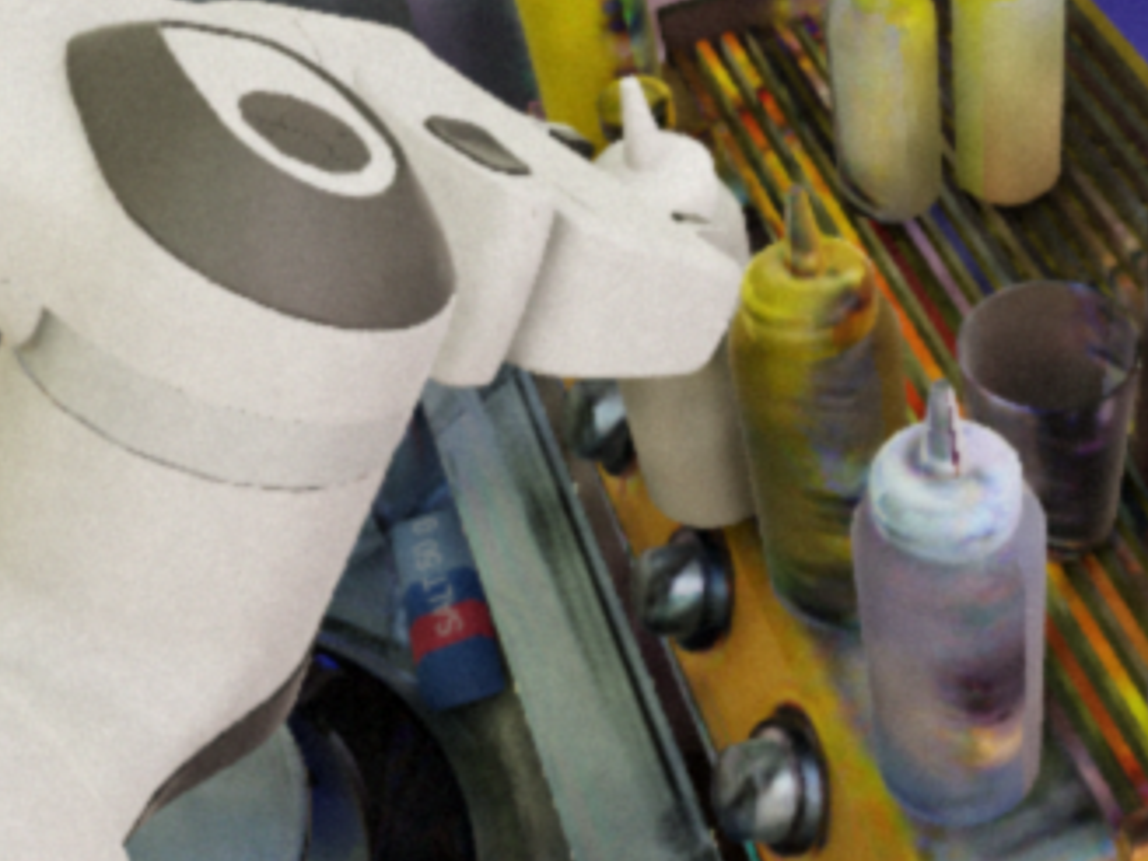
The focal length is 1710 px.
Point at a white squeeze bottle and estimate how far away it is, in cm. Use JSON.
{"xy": [964, 516], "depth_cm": 52.2}
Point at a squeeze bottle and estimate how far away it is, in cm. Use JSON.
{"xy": [859, 22], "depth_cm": 76.4}
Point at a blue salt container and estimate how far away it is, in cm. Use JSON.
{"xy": [439, 561], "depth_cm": 99.5}
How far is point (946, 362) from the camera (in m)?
0.808
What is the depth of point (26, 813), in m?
0.210
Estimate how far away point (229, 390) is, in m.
0.376
